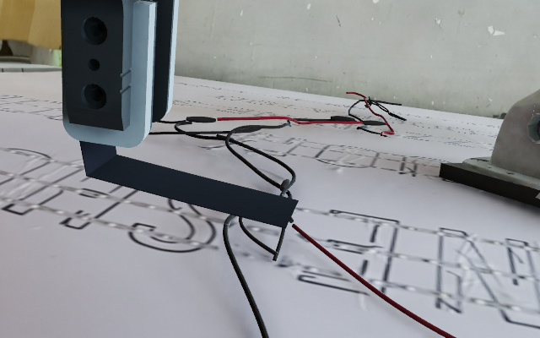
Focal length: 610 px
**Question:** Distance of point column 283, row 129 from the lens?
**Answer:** Around 0.7 m.

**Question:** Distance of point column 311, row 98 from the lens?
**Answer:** Around 1.2 m.

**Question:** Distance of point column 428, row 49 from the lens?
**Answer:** Around 1.4 m.

